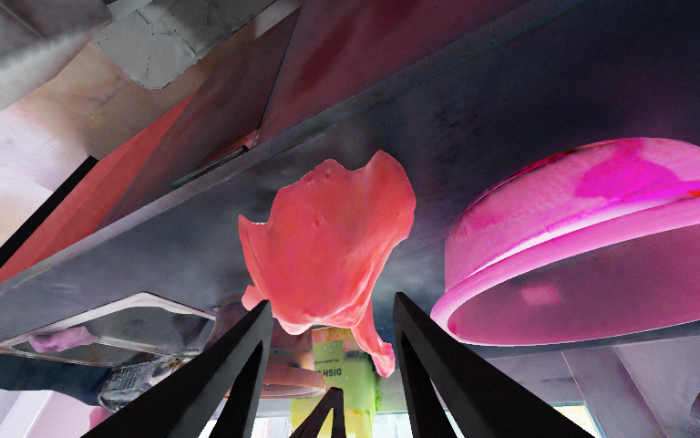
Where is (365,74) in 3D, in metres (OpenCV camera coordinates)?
(0.016, -0.156, 0.280)

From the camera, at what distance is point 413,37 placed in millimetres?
273

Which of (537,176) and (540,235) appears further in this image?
(537,176)

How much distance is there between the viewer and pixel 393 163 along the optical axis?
0.238m

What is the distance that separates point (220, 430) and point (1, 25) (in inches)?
14.36

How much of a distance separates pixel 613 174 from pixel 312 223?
0.756ft

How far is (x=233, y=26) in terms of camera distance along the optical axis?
0.593 metres

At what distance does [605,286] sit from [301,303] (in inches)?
17.66

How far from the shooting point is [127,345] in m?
0.757

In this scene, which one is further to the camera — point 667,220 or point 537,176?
point 537,176

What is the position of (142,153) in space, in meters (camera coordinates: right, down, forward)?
(-0.606, -0.190, 0.754)

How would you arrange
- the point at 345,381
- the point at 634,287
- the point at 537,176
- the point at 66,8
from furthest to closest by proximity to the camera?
the point at 345,381 > the point at 634,287 > the point at 66,8 > the point at 537,176

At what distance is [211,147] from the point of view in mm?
400

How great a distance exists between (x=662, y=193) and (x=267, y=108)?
16.17 inches

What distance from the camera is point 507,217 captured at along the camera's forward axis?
0.232 metres

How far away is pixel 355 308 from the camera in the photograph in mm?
209

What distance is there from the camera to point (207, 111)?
55.5 cm
